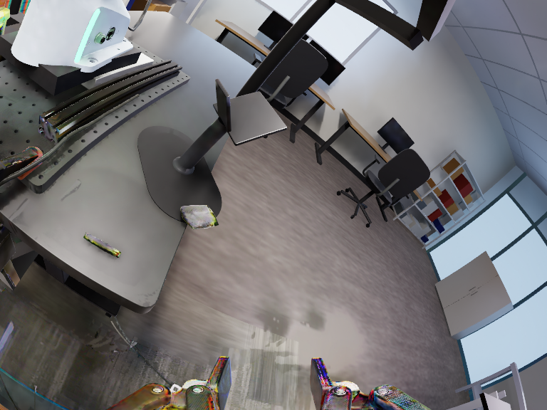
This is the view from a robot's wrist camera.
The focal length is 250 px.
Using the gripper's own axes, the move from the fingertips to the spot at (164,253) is 0.11 metres left, 0.07 metres up and 0.10 metres forward.
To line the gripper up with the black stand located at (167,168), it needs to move 0.14 metres left.
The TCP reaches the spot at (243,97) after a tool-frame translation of 0.04 metres left, 0.28 metres up and 0.16 metres forward.
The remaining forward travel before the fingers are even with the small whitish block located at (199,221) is 0.14 metres.
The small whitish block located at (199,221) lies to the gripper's left.
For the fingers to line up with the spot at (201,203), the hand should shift 0.09 metres left.
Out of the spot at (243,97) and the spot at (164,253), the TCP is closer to the spot at (164,253).
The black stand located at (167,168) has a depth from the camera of 0.31 metres.
